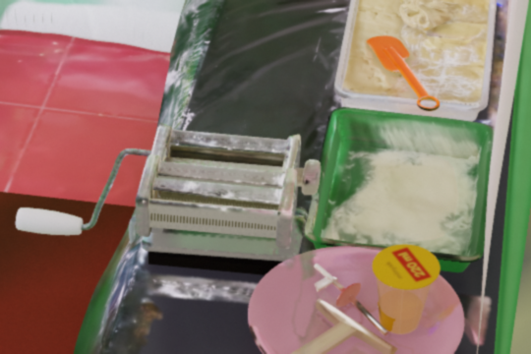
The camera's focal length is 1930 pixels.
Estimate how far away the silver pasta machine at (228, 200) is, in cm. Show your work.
Real size ≈ 17.6 cm
Opposite edges: (137, 192), (296, 206)
Size in the image = √((296 - 137)² + (206 - 192)²) = 160 px
Depth = focal length × real size / size in the image = 1930 × 17.6 / 160 = 212.3 cm
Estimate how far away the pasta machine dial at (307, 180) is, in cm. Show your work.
Real size ≈ 3.9 cm
Opposite edges: (307, 160), (307, 194)
Size in the image = 194 - 160 = 34 px
Depth = focal length × real size / size in the image = 1930 × 3.9 / 34 = 221.4 cm
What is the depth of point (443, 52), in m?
2.532
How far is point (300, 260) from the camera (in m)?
2.195
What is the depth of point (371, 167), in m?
2.368
